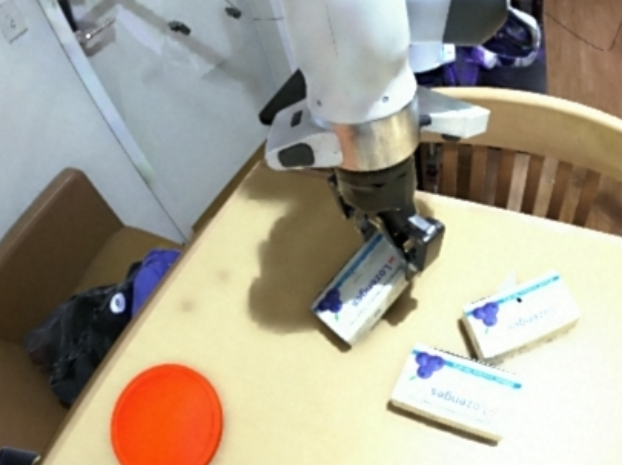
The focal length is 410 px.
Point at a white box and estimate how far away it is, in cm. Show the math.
Pixel: (364, 286)
Edge pixels: (341, 267), (387, 308)
Apparent span = sqrt((387 - 341)**2 + (308 - 267)**2) = 62 px
True span ~ 7.1 cm
Distance = focal length * true span / apparent span = 410 * 7.1 / 62 = 47.0 cm
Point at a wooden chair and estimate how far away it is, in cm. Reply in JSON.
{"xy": [545, 123], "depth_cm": 50.0}
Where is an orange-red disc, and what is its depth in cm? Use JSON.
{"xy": [174, 408], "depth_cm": 42.2}
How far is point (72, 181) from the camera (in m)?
1.042
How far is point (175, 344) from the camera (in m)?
0.493
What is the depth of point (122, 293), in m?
0.773
